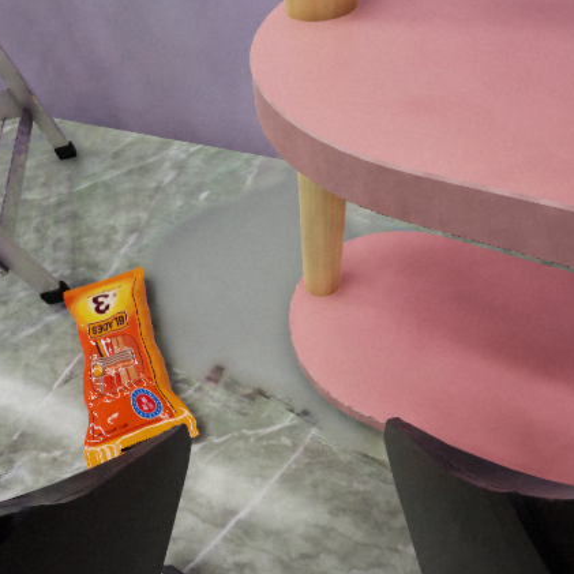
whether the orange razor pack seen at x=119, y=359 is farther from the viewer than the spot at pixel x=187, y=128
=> nope
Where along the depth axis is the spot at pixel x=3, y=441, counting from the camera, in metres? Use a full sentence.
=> The spot at pixel x=3, y=441 lies at roughly 0.253 m from the camera.
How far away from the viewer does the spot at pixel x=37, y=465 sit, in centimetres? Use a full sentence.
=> Relative to the camera, the spot at pixel x=37, y=465 sits at a depth of 23.7 cm.
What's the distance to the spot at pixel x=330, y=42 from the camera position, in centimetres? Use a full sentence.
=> The spot at pixel x=330, y=42 has a depth from the camera of 15.5 cm.
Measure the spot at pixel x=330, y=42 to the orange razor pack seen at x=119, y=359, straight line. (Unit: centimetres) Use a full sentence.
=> The vector from the spot at pixel x=330, y=42 to the orange razor pack seen at x=119, y=359 has a length of 23.5 cm.
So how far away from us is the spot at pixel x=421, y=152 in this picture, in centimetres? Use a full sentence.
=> Measured from the camera, the spot at pixel x=421, y=152 is 10.6 cm away.
